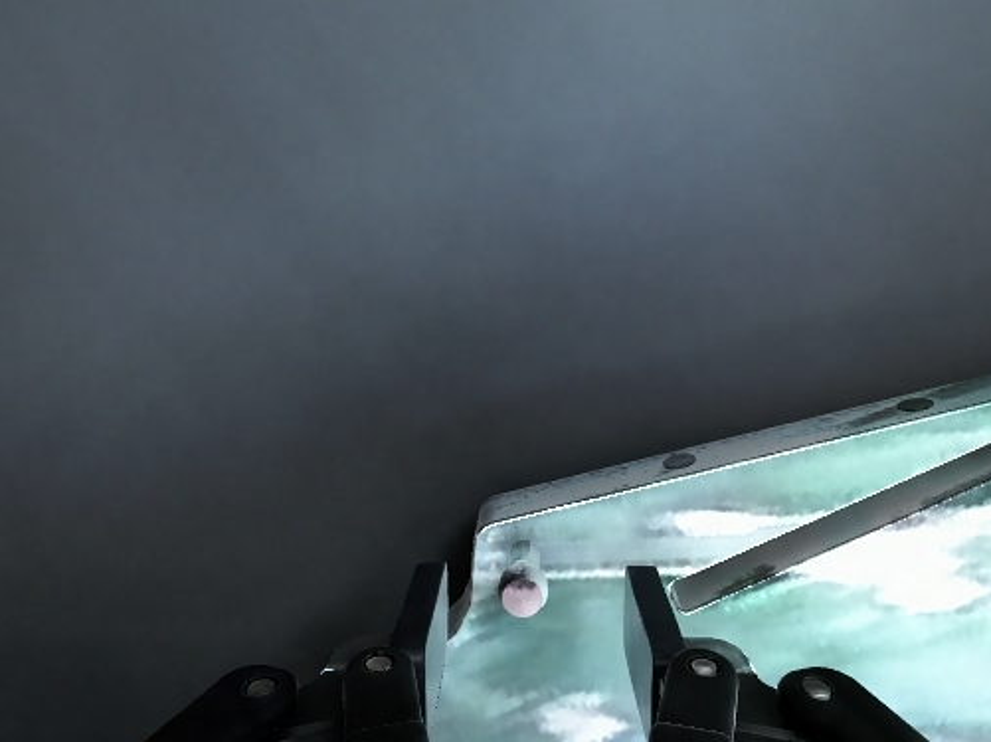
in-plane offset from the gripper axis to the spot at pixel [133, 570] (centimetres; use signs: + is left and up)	(12.0, -1.5)
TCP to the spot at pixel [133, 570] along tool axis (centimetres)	4.6
